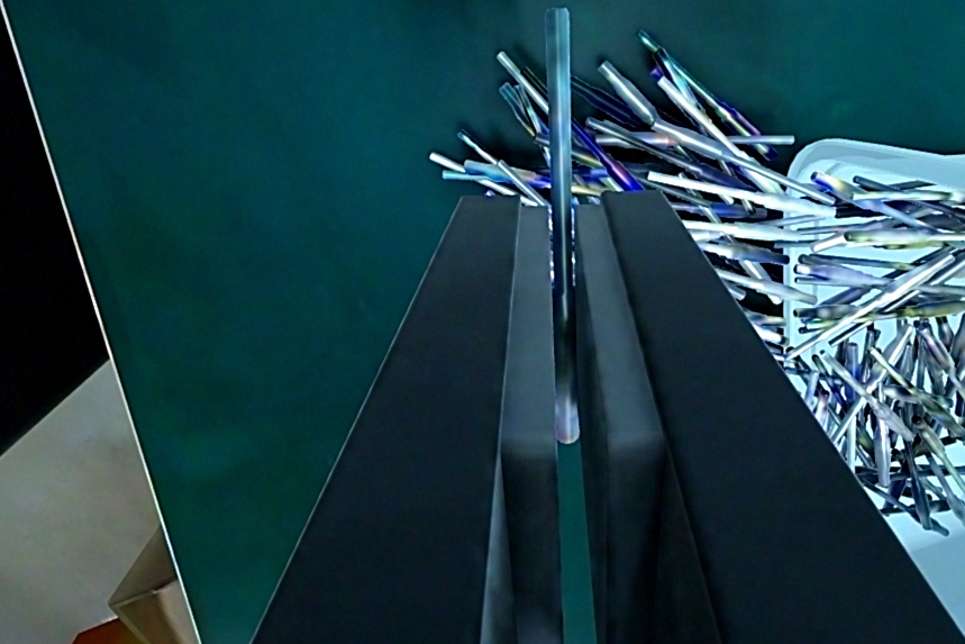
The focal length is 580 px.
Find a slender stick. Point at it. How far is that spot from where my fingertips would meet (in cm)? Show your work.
Where the fingertips would meet: pixel (563, 308), depth ≈ 6.9 cm
Slender stick: pixel (710, 174), depth ≈ 14.9 cm
Ahead = object depth - fingertip depth = 14.9 - 6.9 = 8.0 cm
Right of the fingertips ≈ 4.2 cm
Down from the fingertips ≈ -2.8 cm
Distance = sqrt(ahead^2 + right^2 + down^2) = sqrt(8.0^2 + 4.2^2 + (-2.8)^2) = 9.5 cm
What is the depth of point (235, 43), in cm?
14.8
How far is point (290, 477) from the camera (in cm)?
21.1
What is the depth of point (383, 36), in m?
0.148
